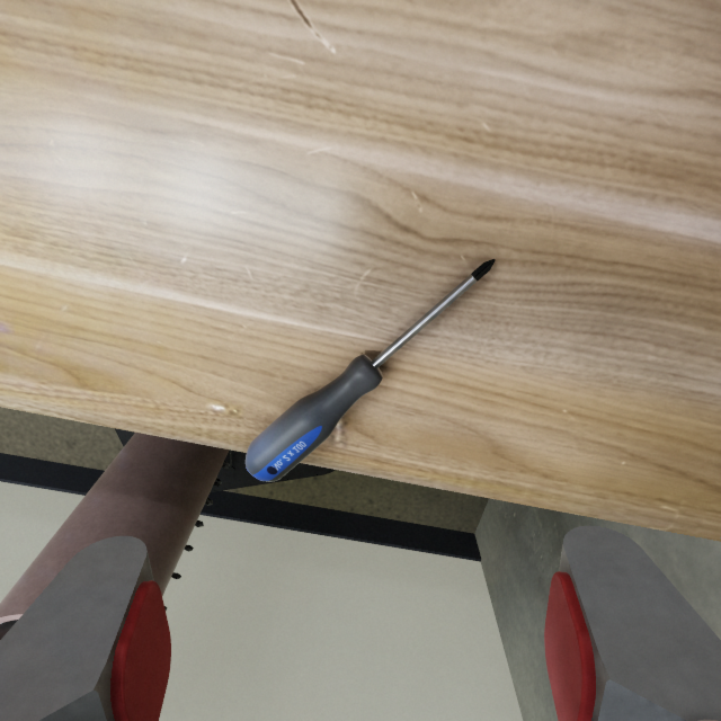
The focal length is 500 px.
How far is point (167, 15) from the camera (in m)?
0.257
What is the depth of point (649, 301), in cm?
31.3
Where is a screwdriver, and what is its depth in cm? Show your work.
Location: (286, 433)
Edges: (250, 473), (495, 259)
Apparent size = √((495 − 250)² + (473 − 259)²) = 325 px
Physical size ≈ 20.8 cm
Distance = focal length × physical size / apparent size = 500 × 20.8 / 325 = 32.0 cm
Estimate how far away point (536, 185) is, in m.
0.287
